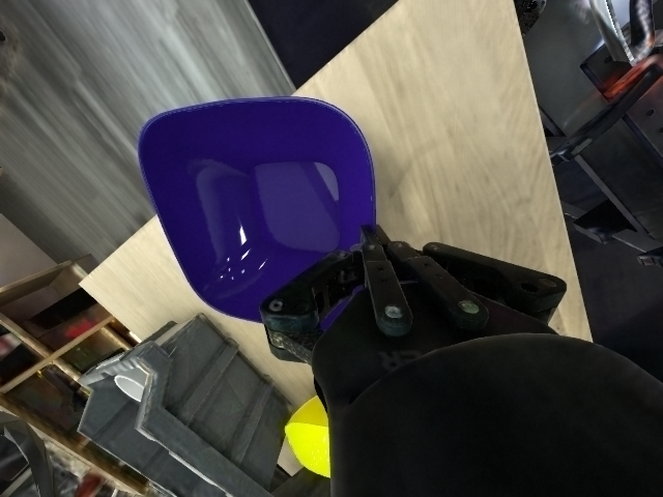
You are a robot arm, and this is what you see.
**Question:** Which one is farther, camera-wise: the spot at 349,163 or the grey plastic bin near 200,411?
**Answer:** The grey plastic bin near 200,411 is the more distant one.

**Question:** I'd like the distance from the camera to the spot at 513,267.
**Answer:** I'd say 10.1 cm.

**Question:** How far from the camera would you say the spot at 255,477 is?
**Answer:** The spot at 255,477 sits about 37.9 cm away.

